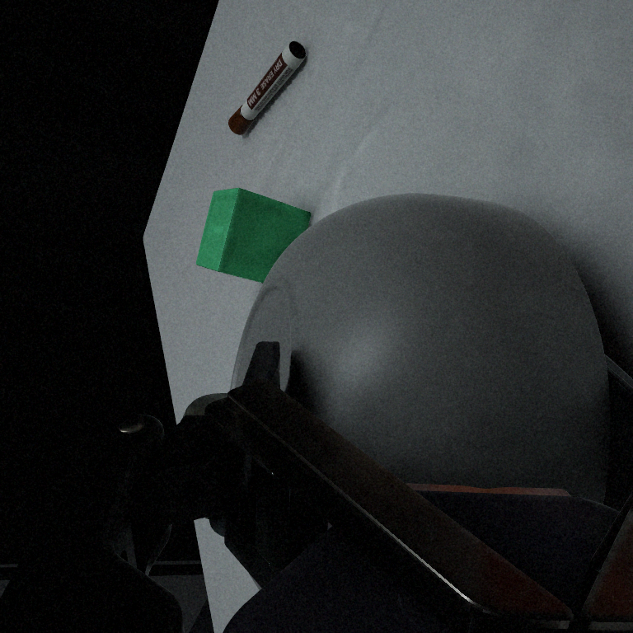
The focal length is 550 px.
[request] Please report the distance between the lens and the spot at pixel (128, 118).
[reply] 100.2 centimeters.
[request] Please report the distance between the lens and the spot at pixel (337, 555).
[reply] 8.2 centimeters.
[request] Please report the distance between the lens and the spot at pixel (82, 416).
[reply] 132.7 centimeters.
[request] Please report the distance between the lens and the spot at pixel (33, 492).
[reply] 136.9 centimeters.
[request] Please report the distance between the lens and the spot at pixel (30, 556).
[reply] 7.7 centimeters.
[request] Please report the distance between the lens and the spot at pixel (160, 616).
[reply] 6.9 centimeters.
